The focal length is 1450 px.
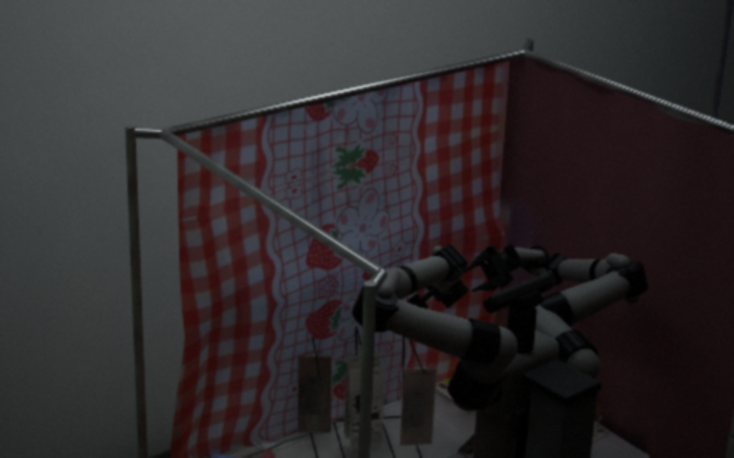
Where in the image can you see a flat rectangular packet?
[320, 404]

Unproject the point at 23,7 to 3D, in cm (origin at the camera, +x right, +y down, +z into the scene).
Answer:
(-92.6, -59.7, 390.1)

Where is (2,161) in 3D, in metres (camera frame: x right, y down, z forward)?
(-1.014, -0.189, 4.021)

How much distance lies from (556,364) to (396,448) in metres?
0.712

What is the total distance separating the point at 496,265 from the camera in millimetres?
3548

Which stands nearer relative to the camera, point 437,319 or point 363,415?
point 363,415

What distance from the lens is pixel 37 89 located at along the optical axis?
401.3 cm

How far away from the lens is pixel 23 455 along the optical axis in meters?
4.417

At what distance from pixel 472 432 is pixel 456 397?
76.1cm

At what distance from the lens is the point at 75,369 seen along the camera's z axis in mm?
4427

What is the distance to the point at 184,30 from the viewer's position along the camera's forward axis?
13.932 feet

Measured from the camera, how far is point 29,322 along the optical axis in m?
4.263

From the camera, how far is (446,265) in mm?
3090

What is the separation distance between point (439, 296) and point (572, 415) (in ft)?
1.530

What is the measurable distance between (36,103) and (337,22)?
1.050 metres

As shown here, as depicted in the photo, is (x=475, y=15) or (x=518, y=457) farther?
(x=475, y=15)

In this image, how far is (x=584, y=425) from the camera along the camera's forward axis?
9.871ft

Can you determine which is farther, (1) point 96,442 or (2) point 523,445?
(1) point 96,442
